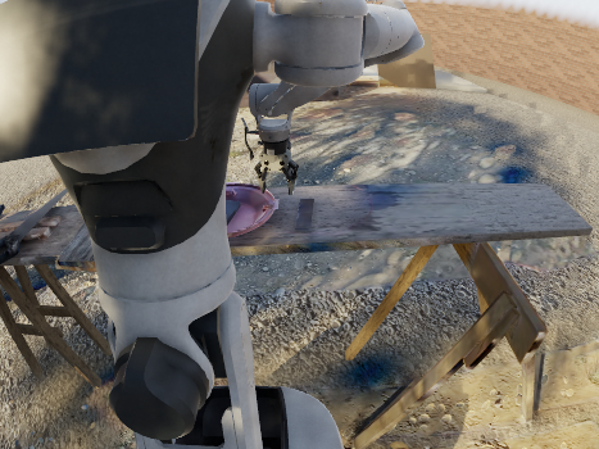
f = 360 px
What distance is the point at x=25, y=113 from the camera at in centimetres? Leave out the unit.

26.0

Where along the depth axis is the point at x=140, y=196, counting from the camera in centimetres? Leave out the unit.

39.2

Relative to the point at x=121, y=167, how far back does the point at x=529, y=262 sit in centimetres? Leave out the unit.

153.9

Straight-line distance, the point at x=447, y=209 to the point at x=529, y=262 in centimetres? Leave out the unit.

136.6

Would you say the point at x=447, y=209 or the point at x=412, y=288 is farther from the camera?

point at x=412, y=288

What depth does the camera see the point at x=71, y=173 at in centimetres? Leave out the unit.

35.8

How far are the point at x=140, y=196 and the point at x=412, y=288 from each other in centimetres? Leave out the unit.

164.4

